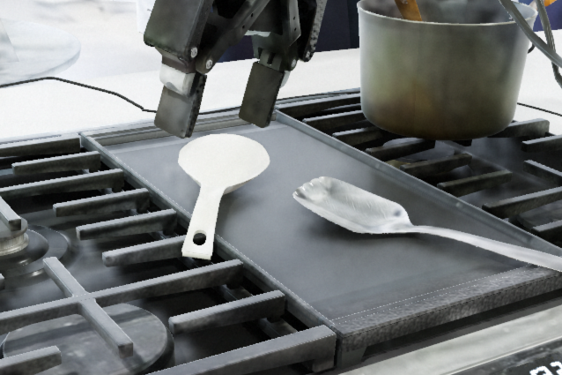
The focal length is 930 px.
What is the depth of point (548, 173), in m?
0.899
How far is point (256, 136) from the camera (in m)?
1.008
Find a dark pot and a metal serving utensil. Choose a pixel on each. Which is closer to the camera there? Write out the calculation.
Dark pot: pixel (412, 91), depth ~ 95.2 cm
Metal serving utensil: pixel (343, 198), depth ~ 81.4 cm
Depths: 81.4 < 95.2
Closer to the camera: metal serving utensil
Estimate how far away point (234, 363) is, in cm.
56.2
